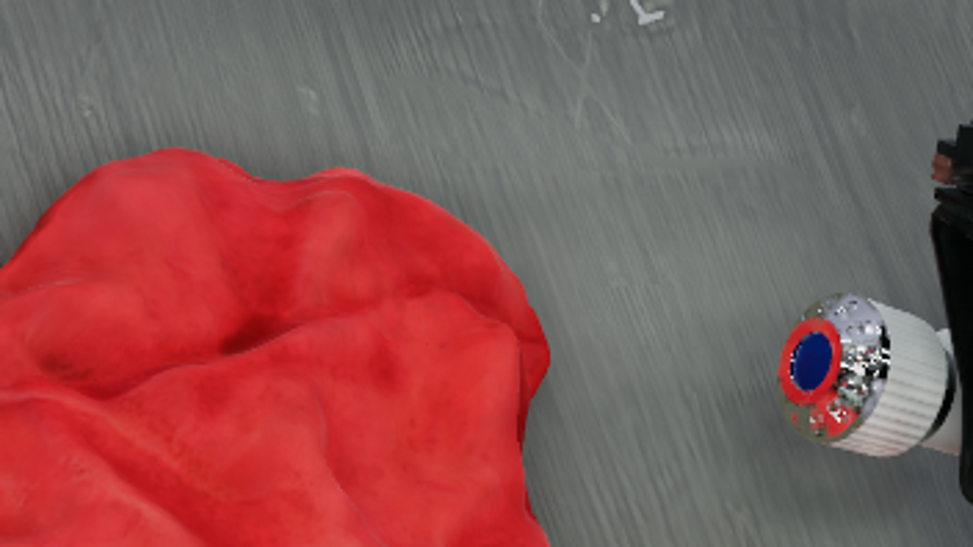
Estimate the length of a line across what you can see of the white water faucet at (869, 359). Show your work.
Real size ≈ 4.0 cm
Edge pixels: (869, 299), (869, 455)
Size in pixels = 455 - 299 = 156 px
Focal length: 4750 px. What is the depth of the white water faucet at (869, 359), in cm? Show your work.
Distance = focal length · real size / size in pixels = 4750 · 4.0 / 156 = 121.8 cm
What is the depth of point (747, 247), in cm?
128.3
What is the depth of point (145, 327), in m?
1.139
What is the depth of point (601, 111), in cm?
128.0
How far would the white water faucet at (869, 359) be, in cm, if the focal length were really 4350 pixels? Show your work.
Distance = focal length · real size / size in pixels = 4350 · 4.0 / 156 = 111.5 cm
